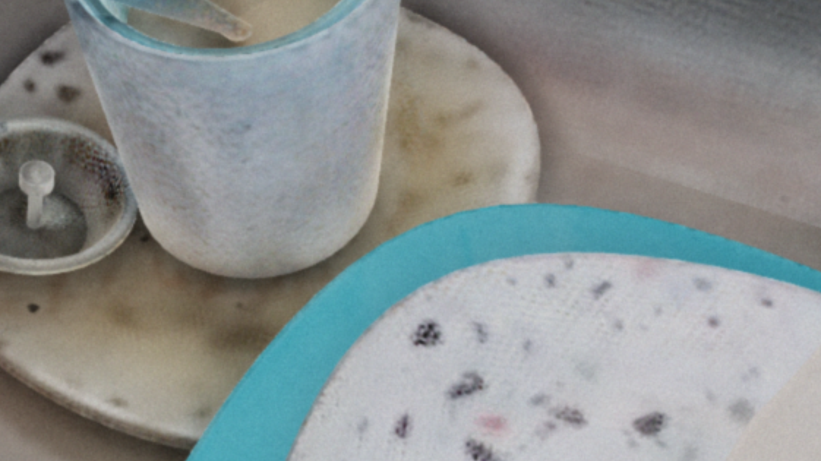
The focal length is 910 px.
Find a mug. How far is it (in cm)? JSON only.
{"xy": [259, 169], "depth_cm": 23.5}
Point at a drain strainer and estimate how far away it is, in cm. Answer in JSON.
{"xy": [82, 207], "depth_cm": 29.6}
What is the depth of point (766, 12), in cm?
29.2
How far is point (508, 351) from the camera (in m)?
0.232
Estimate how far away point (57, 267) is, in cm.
26.0
